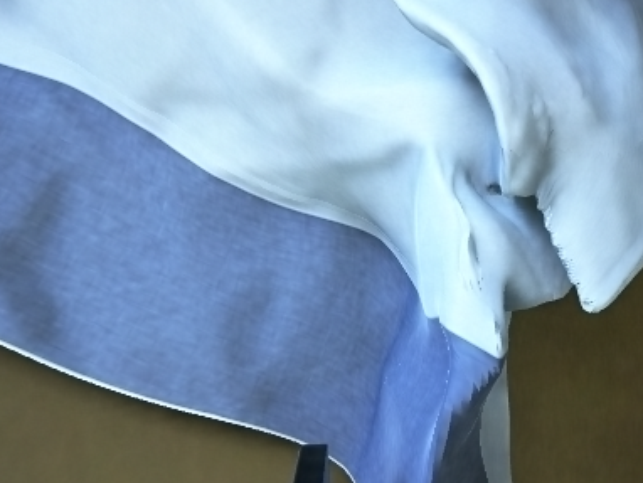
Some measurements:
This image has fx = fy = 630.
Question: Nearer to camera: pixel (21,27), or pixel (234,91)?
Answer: Pixel (234,91).

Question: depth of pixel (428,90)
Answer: 17.1 centimeters.

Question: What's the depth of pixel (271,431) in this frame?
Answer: 21.4 centimeters.

